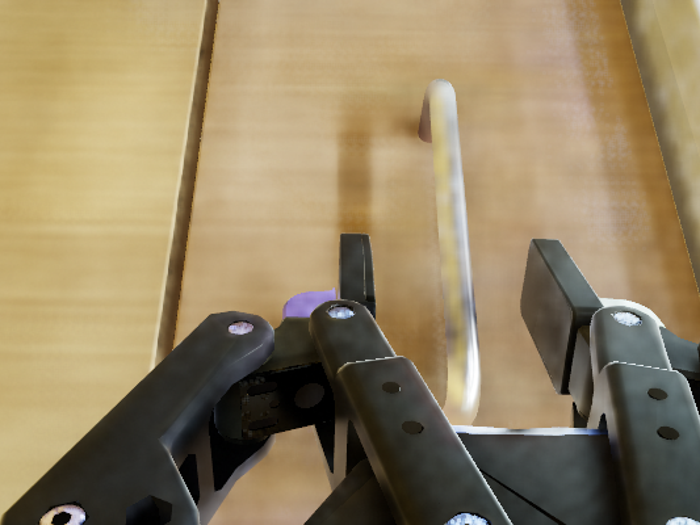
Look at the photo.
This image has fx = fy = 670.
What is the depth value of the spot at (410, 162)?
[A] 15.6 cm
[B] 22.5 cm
B
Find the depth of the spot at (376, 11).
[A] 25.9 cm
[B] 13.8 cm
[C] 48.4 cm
A
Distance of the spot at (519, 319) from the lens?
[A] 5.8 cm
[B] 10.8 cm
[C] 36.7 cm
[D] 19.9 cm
D
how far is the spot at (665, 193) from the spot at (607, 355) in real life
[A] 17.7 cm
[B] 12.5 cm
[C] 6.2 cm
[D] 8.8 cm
B
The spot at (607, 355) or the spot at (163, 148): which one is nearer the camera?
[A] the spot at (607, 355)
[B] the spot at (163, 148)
A
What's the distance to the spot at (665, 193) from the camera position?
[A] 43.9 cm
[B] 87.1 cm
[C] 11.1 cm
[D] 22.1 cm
D
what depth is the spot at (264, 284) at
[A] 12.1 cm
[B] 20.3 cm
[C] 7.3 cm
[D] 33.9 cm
B
